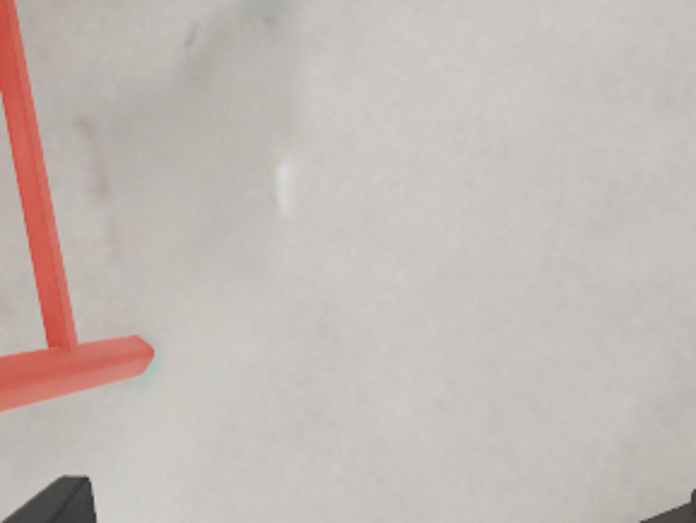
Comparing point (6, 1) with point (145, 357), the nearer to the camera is point (6, 1).
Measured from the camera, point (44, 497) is 10 cm away.
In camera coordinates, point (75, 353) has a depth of 79 cm.
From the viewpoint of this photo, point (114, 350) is 85 cm away.
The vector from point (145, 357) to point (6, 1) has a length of 31 cm.
